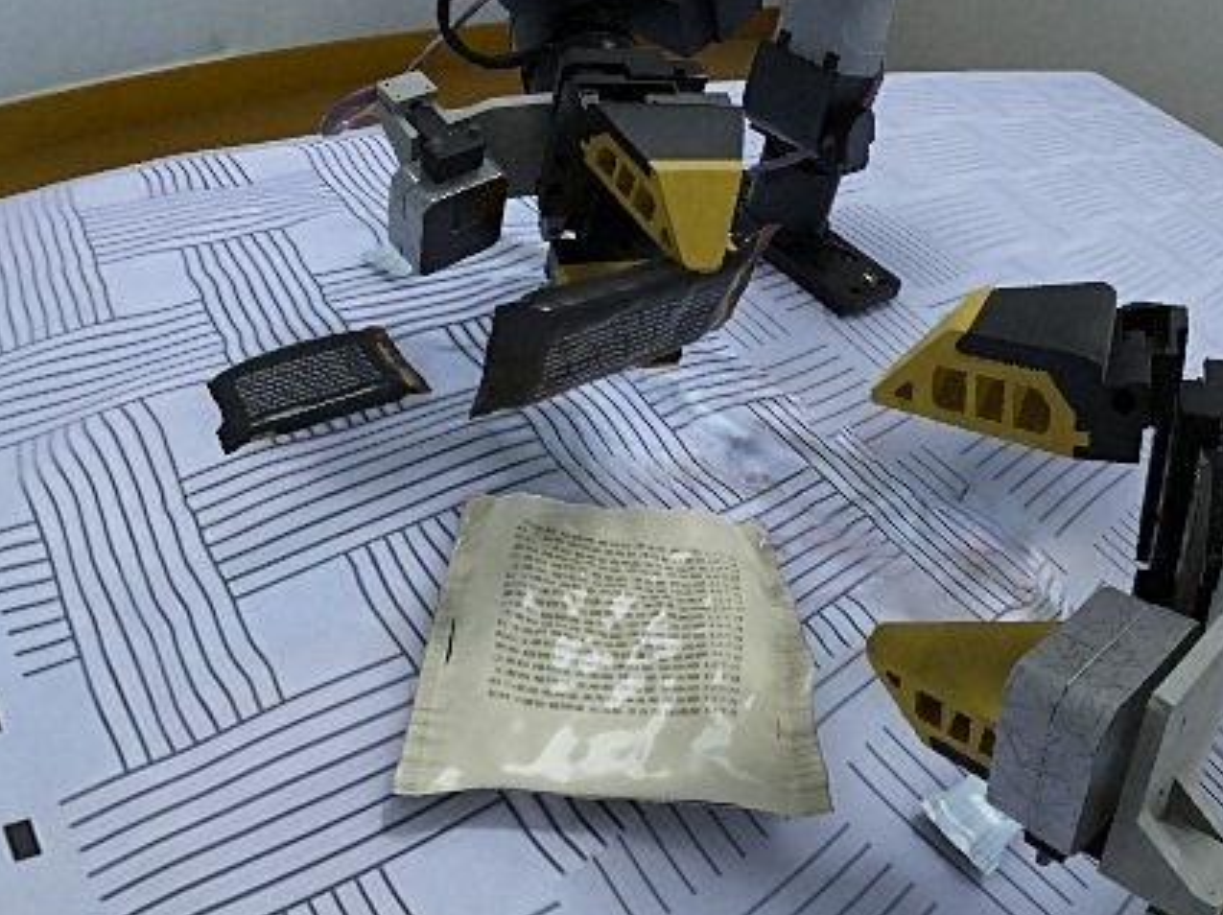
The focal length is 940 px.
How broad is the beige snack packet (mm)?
155 millimetres
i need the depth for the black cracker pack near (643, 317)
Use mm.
324 millimetres
